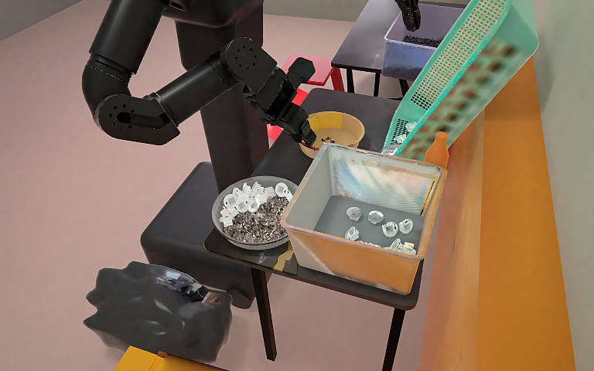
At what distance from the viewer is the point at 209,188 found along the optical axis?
5.353 feet

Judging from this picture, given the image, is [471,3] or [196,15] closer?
[196,15]

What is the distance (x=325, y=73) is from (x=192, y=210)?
105.8 cm

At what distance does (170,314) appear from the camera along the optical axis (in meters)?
1.230

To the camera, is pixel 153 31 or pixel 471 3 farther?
pixel 471 3

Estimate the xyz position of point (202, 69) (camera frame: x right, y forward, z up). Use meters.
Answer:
(-0.185, 0.835, 0.225)

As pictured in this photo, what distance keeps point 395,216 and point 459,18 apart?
0.572 meters

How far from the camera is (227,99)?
44.28 inches

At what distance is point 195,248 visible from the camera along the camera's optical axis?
142.2 centimetres

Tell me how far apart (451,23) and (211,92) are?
4.281 ft

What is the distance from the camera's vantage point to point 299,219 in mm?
941

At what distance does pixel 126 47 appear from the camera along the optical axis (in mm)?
745

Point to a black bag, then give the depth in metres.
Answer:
(175, 317), 1.222 metres

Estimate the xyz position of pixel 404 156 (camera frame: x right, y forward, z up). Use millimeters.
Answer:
(265, 1059, 72)

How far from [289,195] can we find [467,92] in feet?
1.540

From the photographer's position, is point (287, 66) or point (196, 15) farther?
point (287, 66)

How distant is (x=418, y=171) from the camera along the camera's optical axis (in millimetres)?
991

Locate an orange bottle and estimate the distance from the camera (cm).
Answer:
(435,152), 96.5 cm

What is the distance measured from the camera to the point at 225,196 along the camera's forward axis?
1066mm
